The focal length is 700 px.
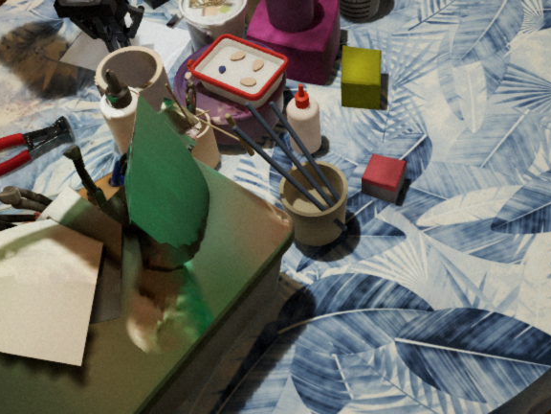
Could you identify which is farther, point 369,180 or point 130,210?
point 369,180

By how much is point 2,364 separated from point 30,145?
46.6 cm

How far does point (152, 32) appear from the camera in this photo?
1315mm

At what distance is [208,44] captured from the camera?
3.938 ft

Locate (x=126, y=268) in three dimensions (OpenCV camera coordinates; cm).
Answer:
(-18.0, 7.5, 85.7)

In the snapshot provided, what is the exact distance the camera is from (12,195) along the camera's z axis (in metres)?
0.891

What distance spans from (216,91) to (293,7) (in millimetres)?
183

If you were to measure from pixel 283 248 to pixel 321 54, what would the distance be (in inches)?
16.29

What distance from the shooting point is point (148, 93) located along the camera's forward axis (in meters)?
1.033

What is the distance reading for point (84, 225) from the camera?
88.5 centimetres

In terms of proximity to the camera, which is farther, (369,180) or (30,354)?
(369,180)

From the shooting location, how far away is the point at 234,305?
82.4 cm

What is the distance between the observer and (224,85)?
1.063 metres

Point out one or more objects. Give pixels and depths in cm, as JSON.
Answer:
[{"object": "green curved sheet", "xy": [170, 176], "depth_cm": 84.1}, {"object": "paper", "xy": [45, 272], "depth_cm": 85.1}]

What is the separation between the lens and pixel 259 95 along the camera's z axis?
1.046m

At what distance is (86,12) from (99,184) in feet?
0.949

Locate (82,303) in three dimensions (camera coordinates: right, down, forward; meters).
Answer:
(-0.223, 0.111, 0.819)

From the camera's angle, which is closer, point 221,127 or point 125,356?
point 125,356
